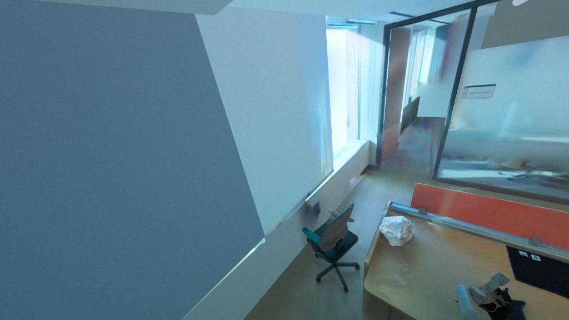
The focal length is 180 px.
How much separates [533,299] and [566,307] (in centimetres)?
13.1

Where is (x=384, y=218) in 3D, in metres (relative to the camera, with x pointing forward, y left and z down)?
(1.702, -0.967, 0.565)

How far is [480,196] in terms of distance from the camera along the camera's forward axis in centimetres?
141.1

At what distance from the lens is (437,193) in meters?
1.591

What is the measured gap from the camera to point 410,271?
1.356 m

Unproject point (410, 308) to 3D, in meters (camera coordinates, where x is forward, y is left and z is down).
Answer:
(1.168, -0.832, 0.979)

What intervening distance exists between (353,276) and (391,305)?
95.2cm

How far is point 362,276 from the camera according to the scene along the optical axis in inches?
80.93

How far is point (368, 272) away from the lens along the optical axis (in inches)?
55.22

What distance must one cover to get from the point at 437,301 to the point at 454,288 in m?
0.178

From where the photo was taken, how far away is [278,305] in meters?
1.947

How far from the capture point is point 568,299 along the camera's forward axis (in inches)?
42.45

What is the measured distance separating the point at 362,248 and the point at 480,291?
5.311 feet

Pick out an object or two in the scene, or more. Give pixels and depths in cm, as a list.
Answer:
- white bag [395,231]: 155.6 cm
- black cloth [547,271]: 121.1 cm
- office chair [335,237]: 174.4 cm

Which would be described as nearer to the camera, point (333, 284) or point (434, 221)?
point (434, 221)

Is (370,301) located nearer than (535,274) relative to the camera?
No

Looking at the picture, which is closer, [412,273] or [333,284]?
[412,273]

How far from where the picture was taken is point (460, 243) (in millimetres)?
1479
